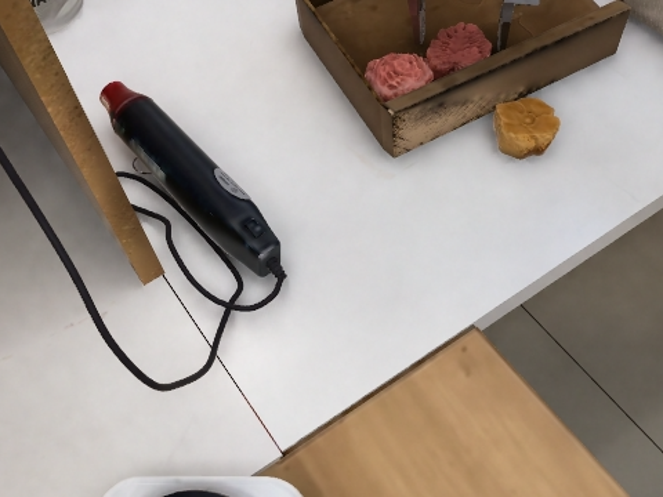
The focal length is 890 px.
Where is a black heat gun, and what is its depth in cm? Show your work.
Position in the image: (134, 112)
Opposite edges: (176, 200), (214, 163)
Size in pixels = √((214 - 176)² + (200 - 163)²) = 53 px
Real size ≈ 4.3 cm
Depth = focal length × real size / size in pixels = 890 × 4.3 / 53 = 72.2 cm
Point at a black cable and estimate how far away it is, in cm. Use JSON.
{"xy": [122, 358], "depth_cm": 50.0}
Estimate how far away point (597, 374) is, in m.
1.436
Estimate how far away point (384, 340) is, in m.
0.665
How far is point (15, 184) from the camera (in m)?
0.444
